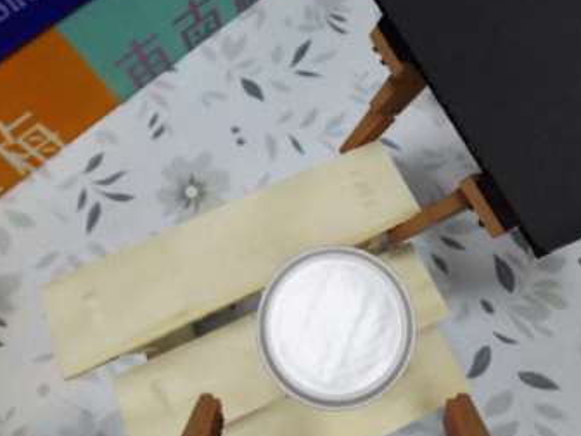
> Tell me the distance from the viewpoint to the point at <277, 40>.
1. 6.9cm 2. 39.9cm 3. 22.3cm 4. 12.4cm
2.
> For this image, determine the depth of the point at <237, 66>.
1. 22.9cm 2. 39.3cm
2.
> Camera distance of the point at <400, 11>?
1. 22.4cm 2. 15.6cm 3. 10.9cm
2.
